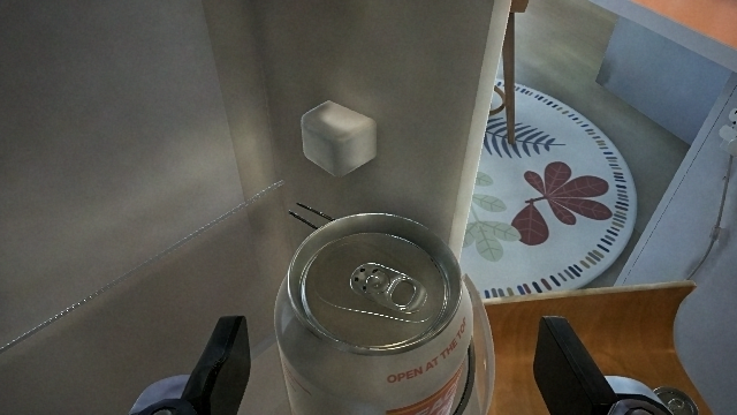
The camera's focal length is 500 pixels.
### Let me know the depth of the drink can near (x=375, y=289).
155 mm

### Camera-to-point at (x=682, y=345) range?
1239 mm

### Tell me the distance from the viewpoint to the point at (x=493, y=401).
754 mm

